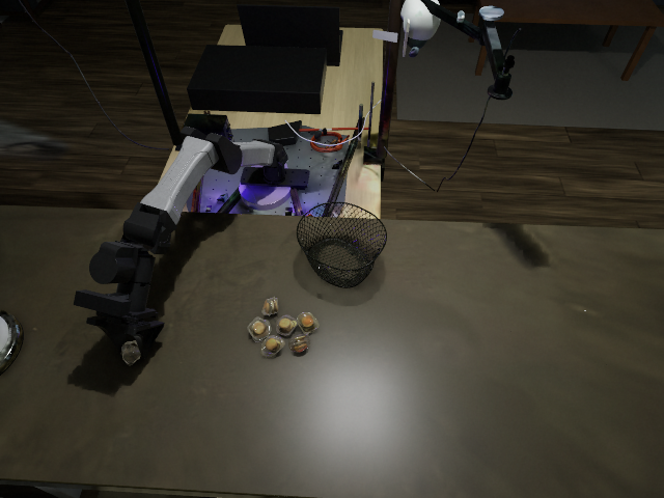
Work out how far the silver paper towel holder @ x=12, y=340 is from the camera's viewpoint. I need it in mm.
956

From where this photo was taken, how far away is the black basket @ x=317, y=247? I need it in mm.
1124

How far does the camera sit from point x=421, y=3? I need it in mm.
1066

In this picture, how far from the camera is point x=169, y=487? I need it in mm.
804

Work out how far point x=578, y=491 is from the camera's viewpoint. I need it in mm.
795

